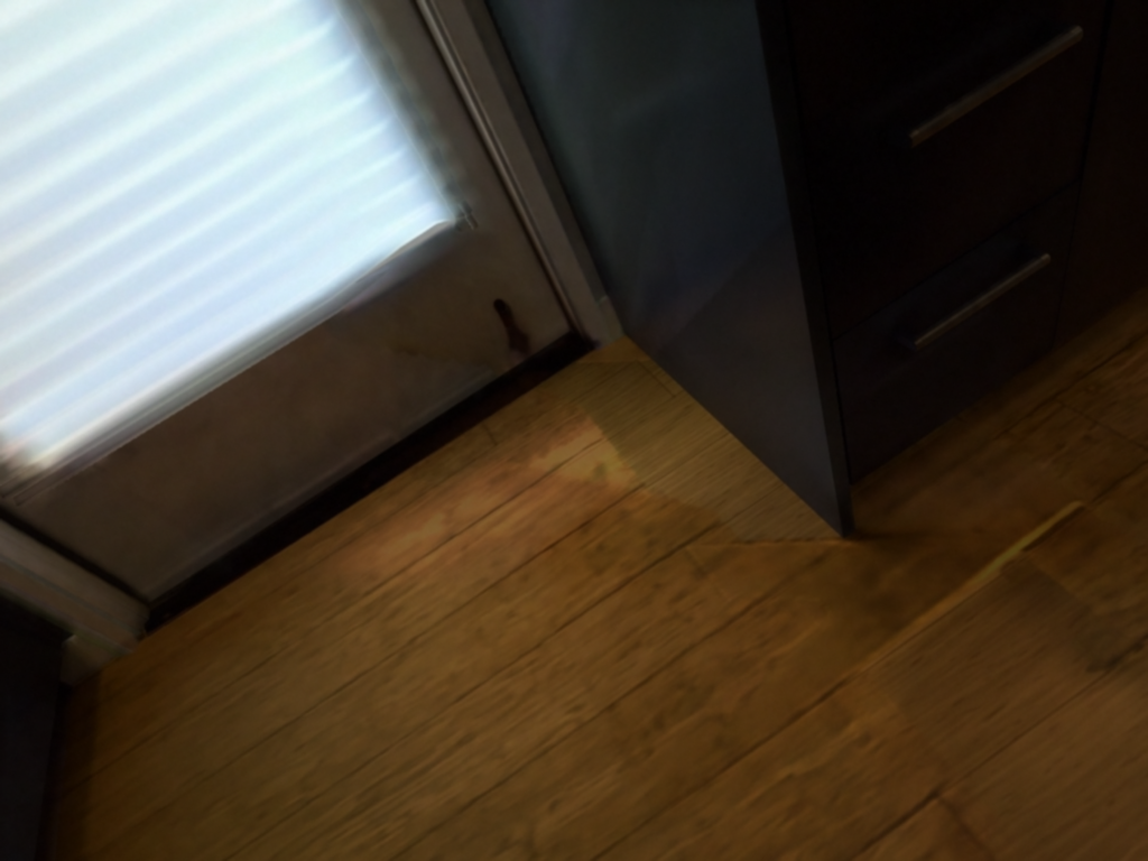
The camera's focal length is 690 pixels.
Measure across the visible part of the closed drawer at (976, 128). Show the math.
Real size ≈ 31.4 cm
Opposite edges: (814, 235), (1098, 48)
Size in pixels = sqrt((1098 - 814)^2 + (235 - 48)^2) = 340 px
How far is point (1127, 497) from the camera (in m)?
0.81
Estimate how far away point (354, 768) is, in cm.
95.1
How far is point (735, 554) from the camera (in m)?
0.95
